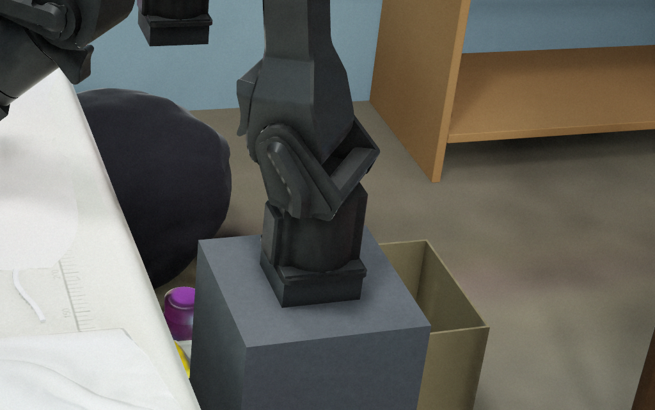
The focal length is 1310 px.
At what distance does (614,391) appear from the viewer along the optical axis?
7.022 ft

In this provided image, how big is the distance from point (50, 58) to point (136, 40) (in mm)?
1779

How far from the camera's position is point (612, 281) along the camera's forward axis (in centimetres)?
242.7

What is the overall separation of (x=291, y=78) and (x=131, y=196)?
117.3cm

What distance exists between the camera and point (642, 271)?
2467 millimetres

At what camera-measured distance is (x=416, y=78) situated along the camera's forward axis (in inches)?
106.54

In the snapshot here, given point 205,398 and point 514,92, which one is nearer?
point 205,398

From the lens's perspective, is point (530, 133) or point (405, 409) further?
point (530, 133)

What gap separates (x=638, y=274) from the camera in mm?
2458

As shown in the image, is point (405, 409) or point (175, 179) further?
point (175, 179)

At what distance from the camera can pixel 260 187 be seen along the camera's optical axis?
8.499ft

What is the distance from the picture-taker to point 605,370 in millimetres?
2186

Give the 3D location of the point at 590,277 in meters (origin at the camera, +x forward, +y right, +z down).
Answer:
(2.433, 0.489, 0.134)

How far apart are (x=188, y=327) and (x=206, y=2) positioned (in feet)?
2.239

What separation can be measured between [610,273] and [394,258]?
0.620 metres

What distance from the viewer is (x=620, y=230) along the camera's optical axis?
2593 mm

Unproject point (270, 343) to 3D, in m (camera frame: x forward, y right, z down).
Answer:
(0.915, -0.040, 0.097)
